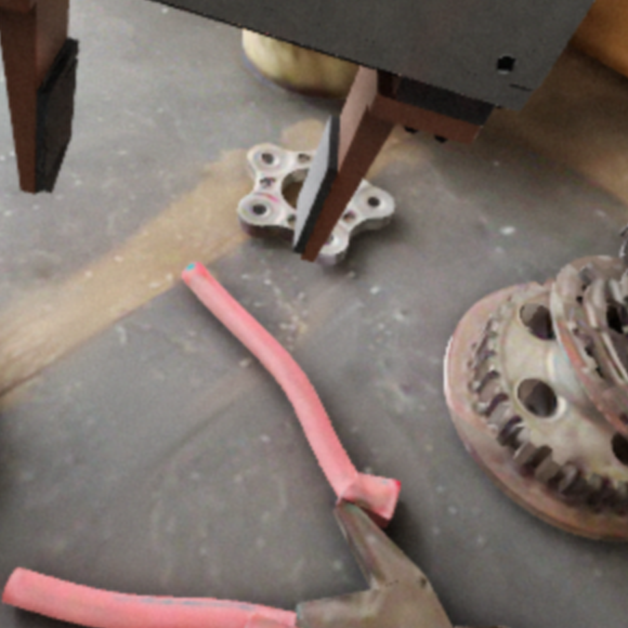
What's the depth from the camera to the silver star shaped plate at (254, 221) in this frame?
11.5 in.
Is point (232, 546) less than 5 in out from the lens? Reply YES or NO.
NO.
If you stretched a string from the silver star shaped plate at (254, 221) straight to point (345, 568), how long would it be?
5.6 in.
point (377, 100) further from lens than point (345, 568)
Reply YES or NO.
NO.
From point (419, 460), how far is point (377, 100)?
5.5 in.
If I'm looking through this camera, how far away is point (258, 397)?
10.0 in.
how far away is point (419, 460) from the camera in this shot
9.8 in.
